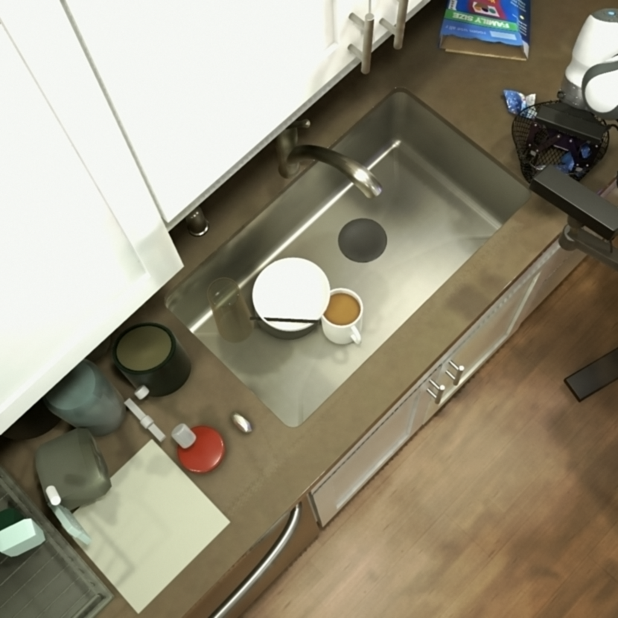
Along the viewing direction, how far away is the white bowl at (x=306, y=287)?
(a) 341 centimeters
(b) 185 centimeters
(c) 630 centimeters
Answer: b
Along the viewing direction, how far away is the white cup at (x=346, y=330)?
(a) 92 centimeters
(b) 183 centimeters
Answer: b
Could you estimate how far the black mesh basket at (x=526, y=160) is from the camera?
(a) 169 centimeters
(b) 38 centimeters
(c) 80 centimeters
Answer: a
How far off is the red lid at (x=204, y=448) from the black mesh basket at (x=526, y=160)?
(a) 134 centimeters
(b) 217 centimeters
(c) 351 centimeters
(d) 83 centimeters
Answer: d
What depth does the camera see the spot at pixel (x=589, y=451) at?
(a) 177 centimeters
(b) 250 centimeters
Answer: b
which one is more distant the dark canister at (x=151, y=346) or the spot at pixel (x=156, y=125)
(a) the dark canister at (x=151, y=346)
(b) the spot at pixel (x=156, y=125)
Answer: a
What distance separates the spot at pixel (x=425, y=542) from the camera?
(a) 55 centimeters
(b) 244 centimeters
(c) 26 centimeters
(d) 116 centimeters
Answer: b
